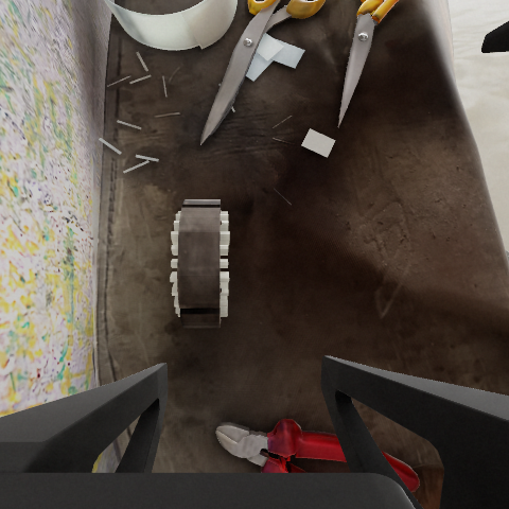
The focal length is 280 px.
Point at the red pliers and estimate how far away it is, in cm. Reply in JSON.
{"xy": [292, 437], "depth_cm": 23.1}
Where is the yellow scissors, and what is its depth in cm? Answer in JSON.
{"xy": [249, 42], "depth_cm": 30.7}
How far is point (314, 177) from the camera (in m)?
0.292
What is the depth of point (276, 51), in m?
0.311
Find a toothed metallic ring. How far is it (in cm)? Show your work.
Pixel: (196, 302)
Opposite edges: (198, 327), (201, 199)
Span in the image = √((201 − 198)² + (327 − 199)²) = 128 px
True span ≈ 9.0 cm
Depth = focal length × true span / span in the image = 280 × 9.0 / 128 = 19.7 cm
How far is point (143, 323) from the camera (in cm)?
26.6
